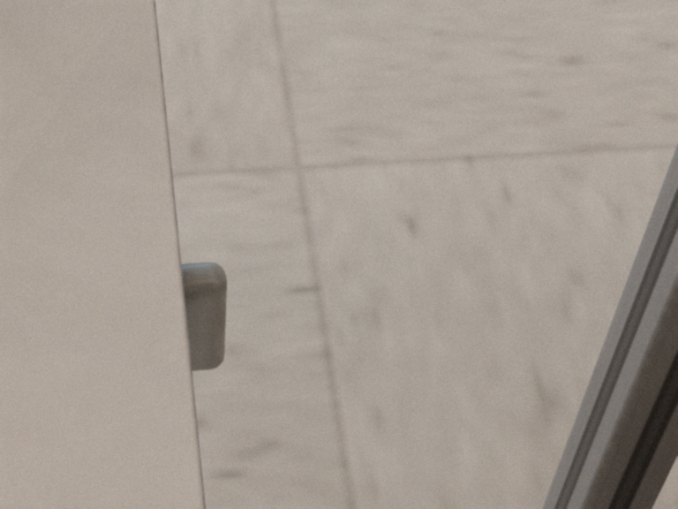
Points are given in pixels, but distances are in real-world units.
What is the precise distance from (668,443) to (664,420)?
0.018 meters

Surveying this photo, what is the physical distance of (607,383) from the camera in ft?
1.900

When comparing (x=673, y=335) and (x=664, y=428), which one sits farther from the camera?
(x=664, y=428)

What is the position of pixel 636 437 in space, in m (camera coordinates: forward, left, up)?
(0.581, -0.107, -0.066)

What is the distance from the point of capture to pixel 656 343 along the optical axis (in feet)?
1.740

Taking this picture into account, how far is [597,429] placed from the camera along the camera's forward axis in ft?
1.954

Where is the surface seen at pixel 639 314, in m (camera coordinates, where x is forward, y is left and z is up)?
(0.539, -0.100, -0.020)

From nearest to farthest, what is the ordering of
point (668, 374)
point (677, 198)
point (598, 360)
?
point (677, 198) → point (668, 374) → point (598, 360)

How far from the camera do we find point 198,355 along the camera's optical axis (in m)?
0.352

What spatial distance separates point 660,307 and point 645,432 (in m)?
0.077

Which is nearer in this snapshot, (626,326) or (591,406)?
(626,326)

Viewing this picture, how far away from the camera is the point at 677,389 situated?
55.7 centimetres

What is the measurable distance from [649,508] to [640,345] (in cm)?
11.4

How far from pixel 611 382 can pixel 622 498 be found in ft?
0.219

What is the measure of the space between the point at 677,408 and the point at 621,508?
0.073 meters

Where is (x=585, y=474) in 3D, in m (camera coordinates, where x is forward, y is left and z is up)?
(0.614, -0.094, -0.084)

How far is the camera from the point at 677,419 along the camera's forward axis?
1.884 ft

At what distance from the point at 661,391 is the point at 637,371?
17 mm

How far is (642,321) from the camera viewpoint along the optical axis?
537mm

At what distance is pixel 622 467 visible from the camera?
598mm

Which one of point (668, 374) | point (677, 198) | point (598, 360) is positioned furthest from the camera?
point (598, 360)

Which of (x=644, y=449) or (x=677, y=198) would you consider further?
(x=644, y=449)

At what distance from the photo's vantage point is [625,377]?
559 millimetres
